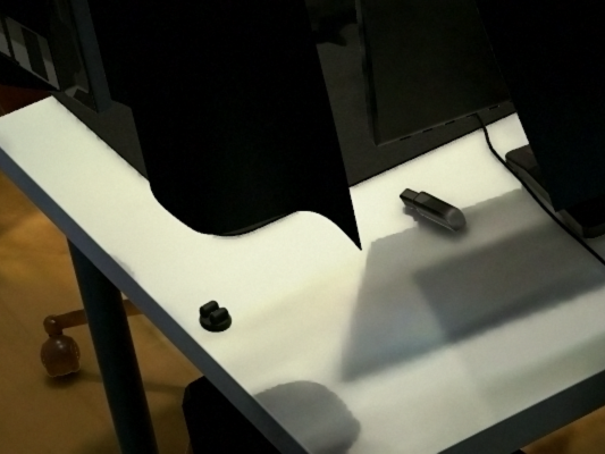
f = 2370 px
does the camera sit more than 4 m from the black cable holder seen at (219,319)
(1) No
(2) Yes
=> 1
Where along the depth axis is the spot at (117,433), counting from the camera?
(1) 4.93 m
(2) 2.51 m
(3) 3.52 m
(4) 1.79 m
=> 2
Which has the lower depth value, the spot at (303,268) or the spot at (106,279)?
(1) the spot at (303,268)
(2) the spot at (106,279)
=> 1
ok so the spot at (301,24) and the spot at (356,271), which one is further away from the camera in this shot
(1) the spot at (301,24)
(2) the spot at (356,271)
=> 2
Identify the one closer to the camera: the spot at (262,8) or the spot at (149,417).
(1) the spot at (262,8)
(2) the spot at (149,417)
=> 1
I want to know how far the black cable holder seen at (219,319) is from the spot at (303,268).
(1) 0.10 m
(2) 0.06 m
=> 1
Could you tell me how far apart the spot at (262,8) and the spot at (301,24) really are?
(1) 0.18 m
(2) 0.10 m
(3) 0.05 m
=> 3
